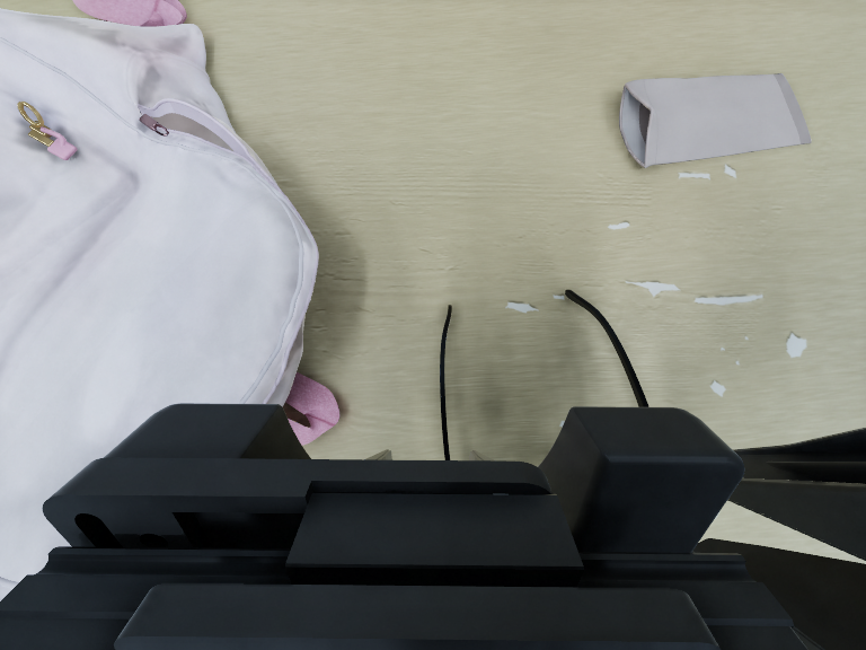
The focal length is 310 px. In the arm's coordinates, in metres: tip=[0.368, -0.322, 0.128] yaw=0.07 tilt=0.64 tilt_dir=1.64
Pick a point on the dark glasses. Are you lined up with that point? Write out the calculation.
Dark glasses: pixel (592, 309)
Spot straight below the gripper: (432, 424)
Offset right in the image ≈ 0.128 m
Offset up in the image ≈ 0.092 m
Image right, in the arm's axes = (cos(yaw), sin(yaw)) = (cos(0.07), sin(0.07)) = (0.998, 0.070)
Image up, in the arm's axes = (-sin(yaw), cos(yaw)) = (-0.070, 0.998)
Move = offset right * image right + offset up * image up = 0.128 * (0.998, 0.070) + 0.092 * (-0.070, 0.998) = (0.121, 0.101) m
Target = tip + move = (0.368, -0.322) + (0.121, 0.101) = (0.489, -0.221) m
Distance to move = sqrt(0.121^2 + 0.101^2) = 0.158 m
Lined up (within 0.02 m)? 0.158 >= 0.02, so no
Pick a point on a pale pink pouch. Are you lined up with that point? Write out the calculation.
Pale pink pouch: pixel (731, 108)
Spot straight below the gripper: (432, 424)
Offset right in the image ≈ 0.283 m
Offset up in the image ≈ 0.290 m
Image right, in the arm's axes = (cos(yaw), sin(yaw)) = (cos(0.07), sin(0.07)) = (0.998, 0.070)
Image up, in the arm's axes = (-sin(yaw), cos(yaw)) = (-0.070, 0.998)
Move = offset right * image right + offset up * image up = 0.283 * (0.998, 0.070) + 0.290 * (-0.070, 0.998) = (0.262, 0.309) m
Target = tip + move = (0.368, -0.322) + (0.262, 0.309) = (0.630, -0.013) m
Distance to move = sqrt(0.262^2 + 0.309^2) = 0.405 m
Lined up (within 0.02 m)? 0.405 >= 0.02, so no
